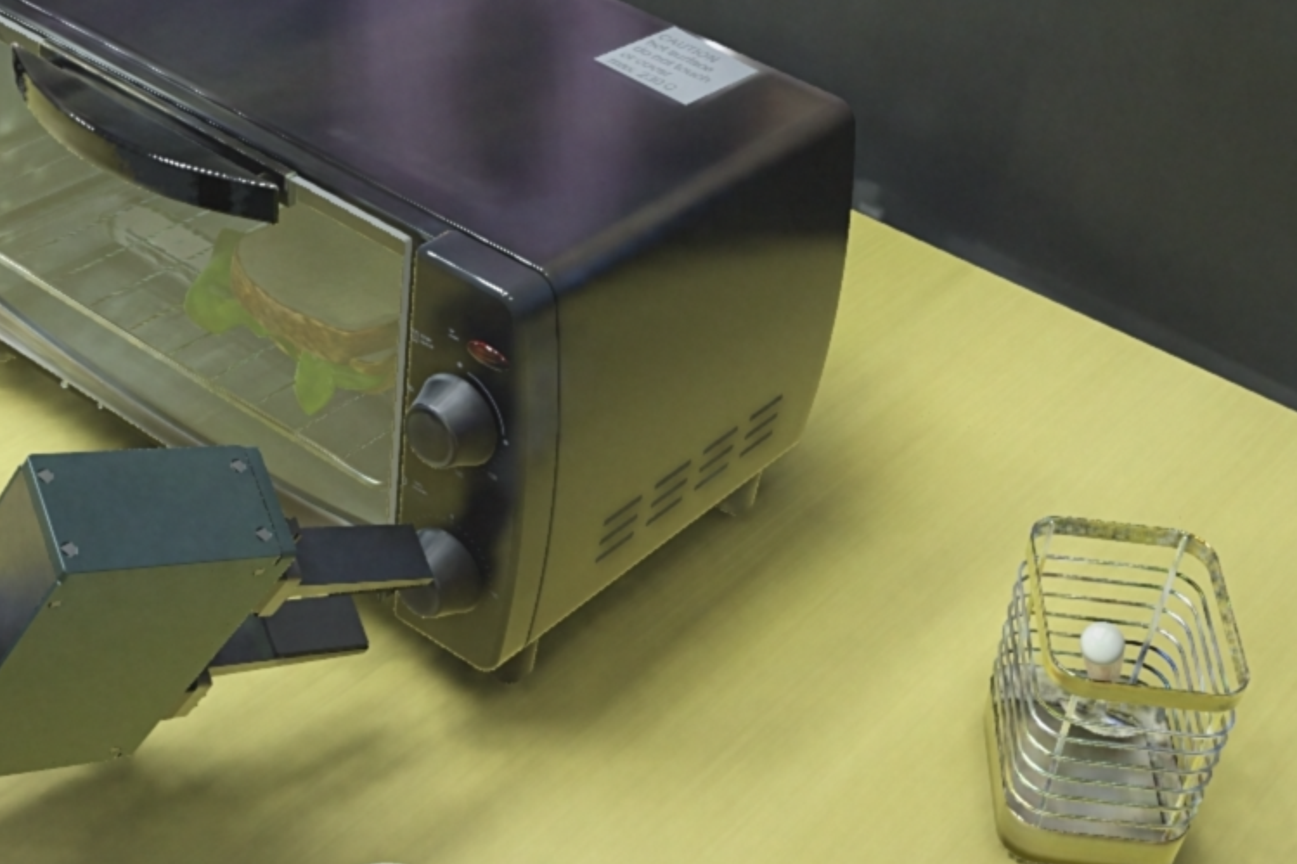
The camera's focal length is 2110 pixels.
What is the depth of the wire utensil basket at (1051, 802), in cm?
86.6
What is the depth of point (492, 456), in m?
0.782
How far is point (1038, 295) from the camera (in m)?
1.177
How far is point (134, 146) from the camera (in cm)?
79.2
